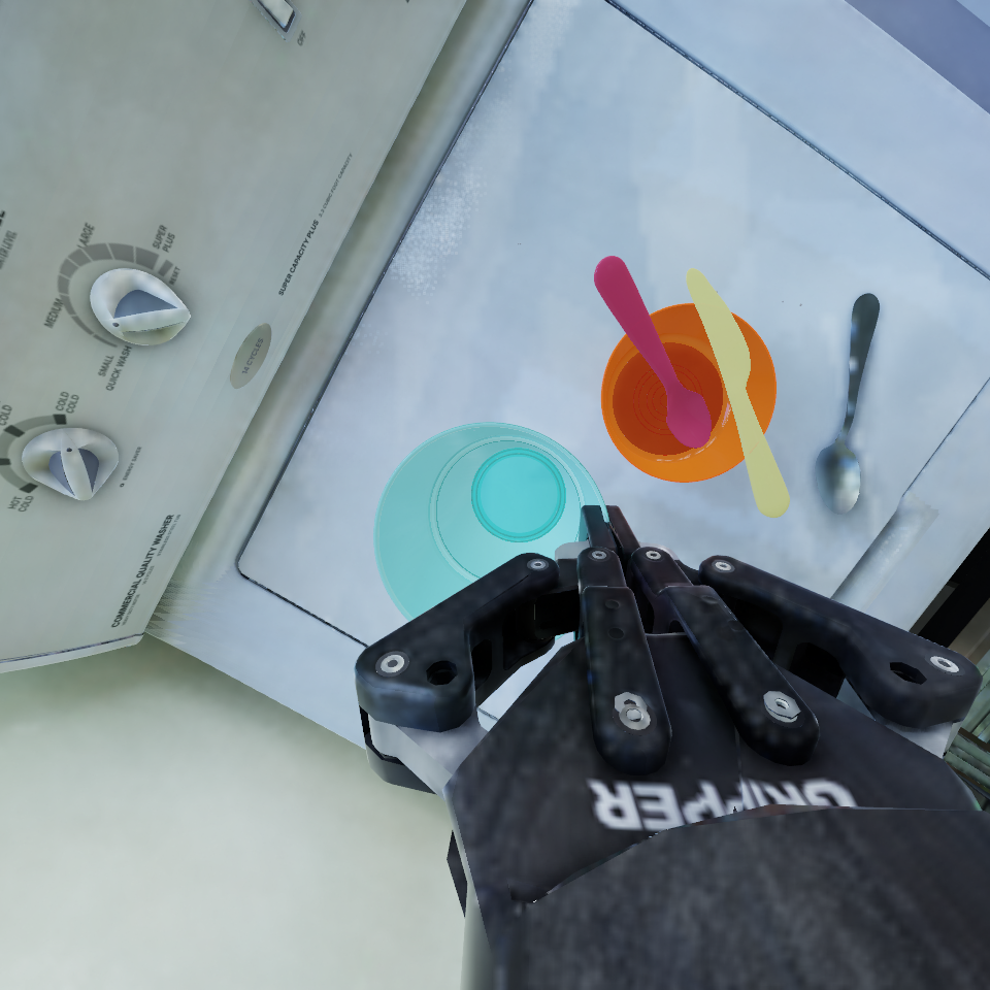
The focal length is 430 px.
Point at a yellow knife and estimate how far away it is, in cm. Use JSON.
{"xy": [713, 311], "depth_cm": 28.3}
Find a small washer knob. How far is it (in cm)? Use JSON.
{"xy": [38, 456], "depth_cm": 23.3}
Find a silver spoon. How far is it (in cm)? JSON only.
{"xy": [838, 489], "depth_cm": 34.1}
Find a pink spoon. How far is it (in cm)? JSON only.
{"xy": [620, 288], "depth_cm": 26.6}
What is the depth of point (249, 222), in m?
0.25
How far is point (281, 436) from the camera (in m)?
0.34
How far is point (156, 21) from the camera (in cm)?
19.1
